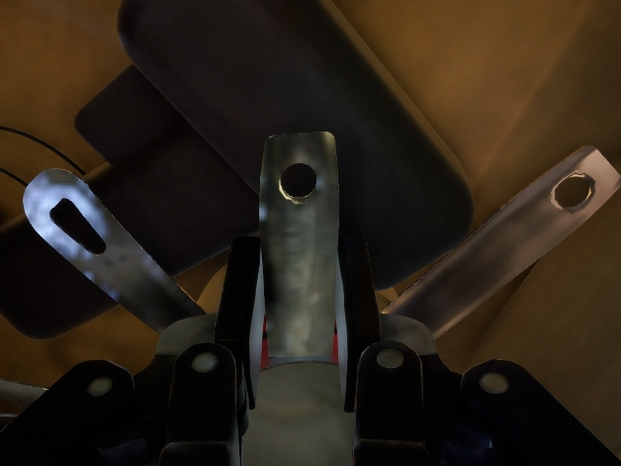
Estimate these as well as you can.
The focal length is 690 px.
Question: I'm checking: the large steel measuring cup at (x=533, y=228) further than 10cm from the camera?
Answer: yes

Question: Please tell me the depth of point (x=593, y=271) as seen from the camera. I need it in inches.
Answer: Close to 7.9in.

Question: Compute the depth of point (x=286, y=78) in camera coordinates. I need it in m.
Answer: 0.163m, roughly.

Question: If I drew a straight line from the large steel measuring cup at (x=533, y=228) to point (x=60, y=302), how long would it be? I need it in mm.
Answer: My estimate is 141mm.

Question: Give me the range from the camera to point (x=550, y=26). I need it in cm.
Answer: About 20.0cm.

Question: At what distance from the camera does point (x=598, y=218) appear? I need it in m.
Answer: Around 0.211m.

